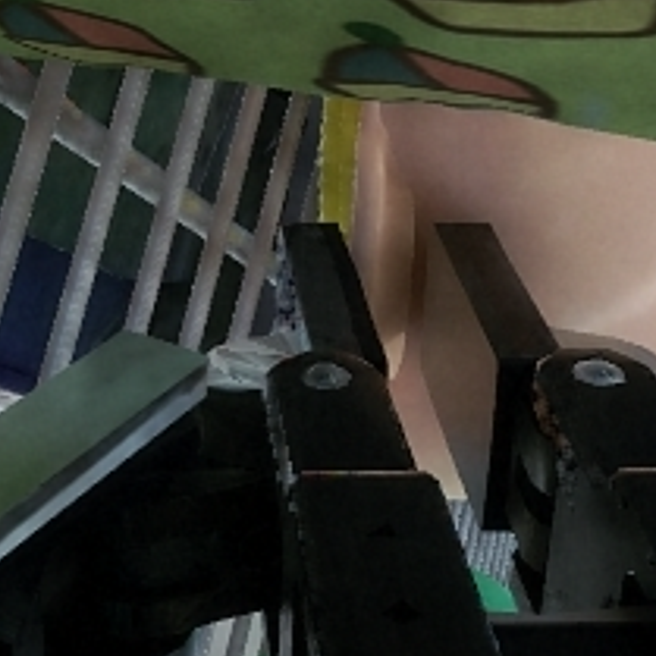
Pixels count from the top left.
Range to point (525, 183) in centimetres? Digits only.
17.4
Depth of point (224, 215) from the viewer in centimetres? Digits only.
21.0
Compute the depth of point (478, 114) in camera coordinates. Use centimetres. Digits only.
17.3
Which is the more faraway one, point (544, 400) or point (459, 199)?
point (459, 199)
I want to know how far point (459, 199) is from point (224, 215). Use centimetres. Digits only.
4.8
